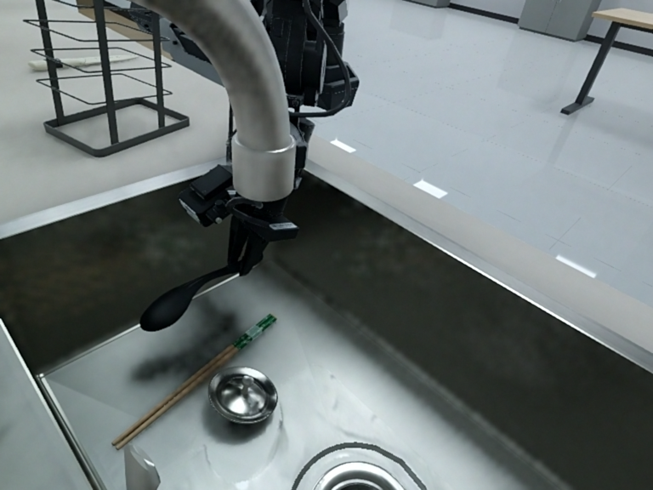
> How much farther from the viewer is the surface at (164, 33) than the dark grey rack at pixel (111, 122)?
581 millimeters
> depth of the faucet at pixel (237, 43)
112 millimeters
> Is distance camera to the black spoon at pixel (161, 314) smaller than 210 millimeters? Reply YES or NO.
NO
